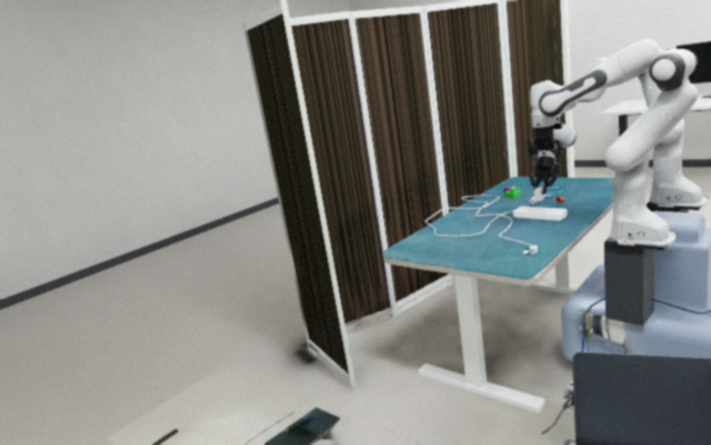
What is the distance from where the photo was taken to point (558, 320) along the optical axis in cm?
280.2

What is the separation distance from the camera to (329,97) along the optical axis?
270.5 centimetres

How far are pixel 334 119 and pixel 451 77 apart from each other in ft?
2.894

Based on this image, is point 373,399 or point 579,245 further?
point 579,245

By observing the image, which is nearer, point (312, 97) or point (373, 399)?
point (373, 399)

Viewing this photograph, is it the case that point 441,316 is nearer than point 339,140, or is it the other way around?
point 339,140

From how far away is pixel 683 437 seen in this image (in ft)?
4.155

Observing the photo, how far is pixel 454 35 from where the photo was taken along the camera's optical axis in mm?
3110

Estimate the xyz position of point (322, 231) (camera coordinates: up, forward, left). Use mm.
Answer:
(-42, 2290, 145)

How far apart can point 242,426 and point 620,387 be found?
161.1 cm

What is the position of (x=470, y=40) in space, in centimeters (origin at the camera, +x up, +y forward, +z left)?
(111.1, 315.9, -70.3)

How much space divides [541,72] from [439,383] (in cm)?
219.9

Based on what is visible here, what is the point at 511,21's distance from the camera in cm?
323.4

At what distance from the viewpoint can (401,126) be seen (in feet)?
9.875

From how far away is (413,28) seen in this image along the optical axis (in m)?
2.975

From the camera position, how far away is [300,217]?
2.494 m

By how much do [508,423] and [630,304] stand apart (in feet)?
2.227
